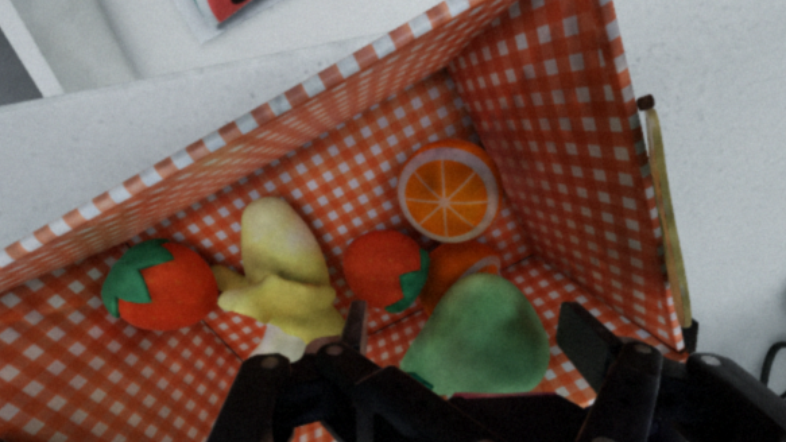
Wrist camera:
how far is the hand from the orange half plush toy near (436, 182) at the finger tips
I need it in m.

0.062 metres

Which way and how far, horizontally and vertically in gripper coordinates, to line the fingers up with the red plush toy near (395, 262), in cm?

left: 3.0 centimetres and up: 1.6 centimetres

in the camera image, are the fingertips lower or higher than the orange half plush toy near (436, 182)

lower

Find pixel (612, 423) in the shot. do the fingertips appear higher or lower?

higher

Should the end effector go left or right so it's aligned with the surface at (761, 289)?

right

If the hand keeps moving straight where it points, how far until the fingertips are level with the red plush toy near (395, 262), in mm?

22 millimetres

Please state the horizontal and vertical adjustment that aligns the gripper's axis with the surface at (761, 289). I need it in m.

right: 0.271 metres and down: 0.041 metres

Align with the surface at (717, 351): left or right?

right

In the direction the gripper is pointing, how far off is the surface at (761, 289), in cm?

10.3 centimetres

